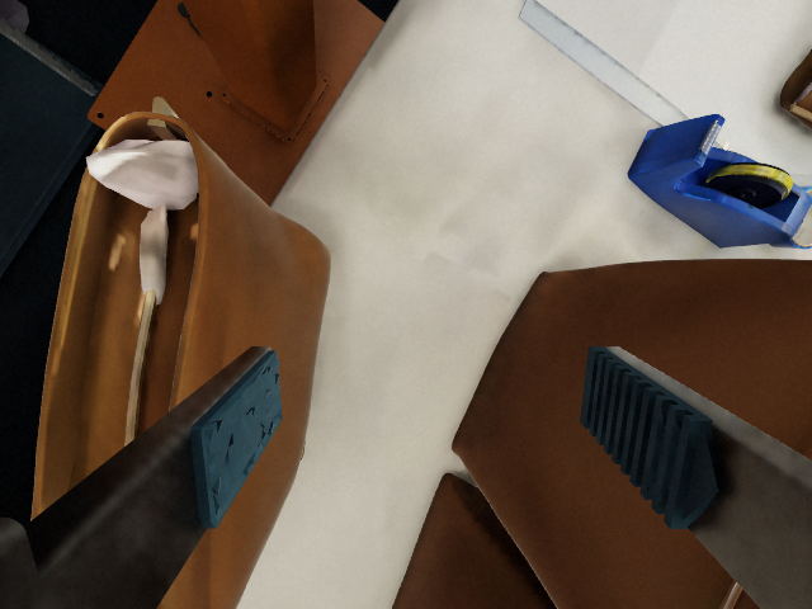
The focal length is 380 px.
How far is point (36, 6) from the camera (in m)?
0.961
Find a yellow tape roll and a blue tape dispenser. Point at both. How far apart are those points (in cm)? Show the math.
Yellow tape roll: pixel (753, 178), depth ≈ 43.0 cm
Blue tape dispenser: pixel (688, 149), depth ≈ 42.9 cm
Difference across the image ≈ 8.1 cm
Depth difference = 43.0 − 42.9 = 0.1 cm
Distance = √(difference across the image² + depth difference²) = √(8.1² + 0.1²) = 8.1 cm
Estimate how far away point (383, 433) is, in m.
0.469
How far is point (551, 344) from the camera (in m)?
0.387
